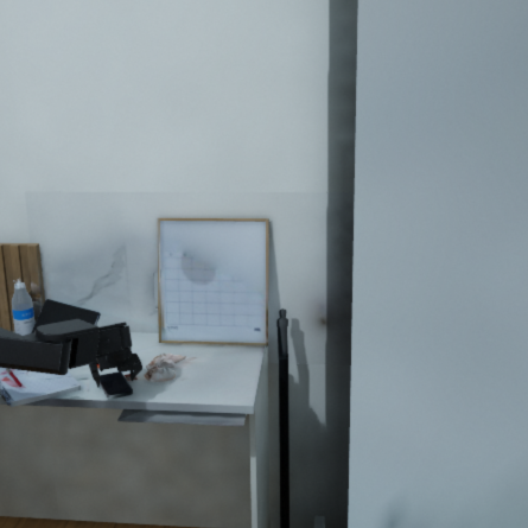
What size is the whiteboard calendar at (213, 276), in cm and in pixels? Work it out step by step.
Physical size ≈ 41.9 cm
Endpoints: (213, 218), (213, 343)
Size in pixels = 343 - 218 = 125 px
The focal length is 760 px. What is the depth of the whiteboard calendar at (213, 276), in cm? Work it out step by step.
Depth = focal length · physical size / size in pixels = 760 · 41.9 / 125 = 254.8 cm
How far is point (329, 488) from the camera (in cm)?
275.5
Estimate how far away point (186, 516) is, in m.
2.863
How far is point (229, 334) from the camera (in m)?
2.541
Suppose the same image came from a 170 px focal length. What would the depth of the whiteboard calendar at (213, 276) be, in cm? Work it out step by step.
Depth = focal length · physical size / size in pixels = 170 · 41.9 / 125 = 57.0 cm
